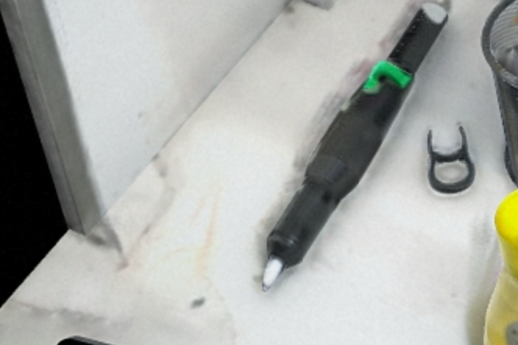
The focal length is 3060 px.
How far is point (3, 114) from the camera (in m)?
1.836
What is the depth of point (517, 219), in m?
1.576
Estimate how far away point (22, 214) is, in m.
1.894
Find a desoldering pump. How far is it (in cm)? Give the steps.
Position in the image: (340, 149)
Edge pixels: (332, 119), (379, 148)
Apparent size = √((379 − 332)² + (148 − 119)²) = 55 px
Physical size ≈ 3.1 cm
Depth = focal length × physical size / apparent size = 3060 × 3.1 / 55 = 172.5 cm
